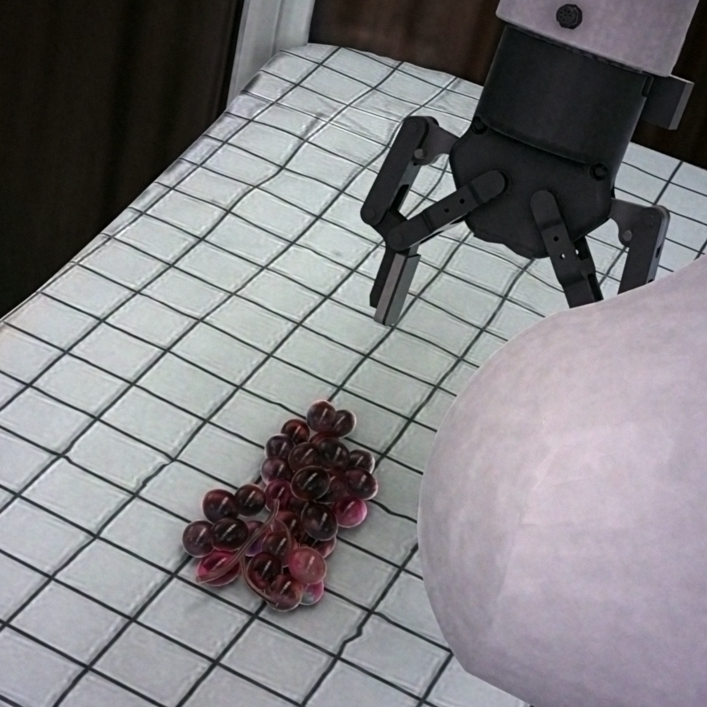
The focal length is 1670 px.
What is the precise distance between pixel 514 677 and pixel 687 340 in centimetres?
9.1

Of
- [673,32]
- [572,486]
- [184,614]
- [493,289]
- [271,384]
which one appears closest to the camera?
[572,486]

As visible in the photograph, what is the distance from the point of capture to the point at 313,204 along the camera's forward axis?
1.145m

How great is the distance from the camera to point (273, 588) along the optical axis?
2.750 feet

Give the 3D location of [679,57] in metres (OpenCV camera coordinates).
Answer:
(0.253, -0.229, 1.296)

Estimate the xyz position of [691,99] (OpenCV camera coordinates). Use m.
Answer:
(0.267, -0.200, 1.321)

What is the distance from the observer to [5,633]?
804 millimetres

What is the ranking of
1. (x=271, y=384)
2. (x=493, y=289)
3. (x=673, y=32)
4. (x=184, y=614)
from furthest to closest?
(x=493, y=289) > (x=271, y=384) > (x=184, y=614) > (x=673, y=32)

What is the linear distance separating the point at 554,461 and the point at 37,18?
1.105 metres

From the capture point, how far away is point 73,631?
2.668 ft

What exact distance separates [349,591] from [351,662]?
0.049 metres

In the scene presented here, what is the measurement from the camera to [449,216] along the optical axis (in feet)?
2.673

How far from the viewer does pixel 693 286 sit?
0.382 m

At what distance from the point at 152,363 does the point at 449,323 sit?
20.0 centimetres

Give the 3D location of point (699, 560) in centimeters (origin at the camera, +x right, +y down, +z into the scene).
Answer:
(7.5, 4.5, 36.2)

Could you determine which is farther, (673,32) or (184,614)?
(184,614)

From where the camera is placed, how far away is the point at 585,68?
76.5 centimetres

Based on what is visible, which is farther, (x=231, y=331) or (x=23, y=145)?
(x=23, y=145)

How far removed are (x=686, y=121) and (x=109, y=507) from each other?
0.654 m

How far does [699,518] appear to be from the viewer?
0.361 metres

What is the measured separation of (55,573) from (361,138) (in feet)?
1.612

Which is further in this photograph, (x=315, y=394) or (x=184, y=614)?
(x=315, y=394)

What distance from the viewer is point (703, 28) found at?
4.201ft
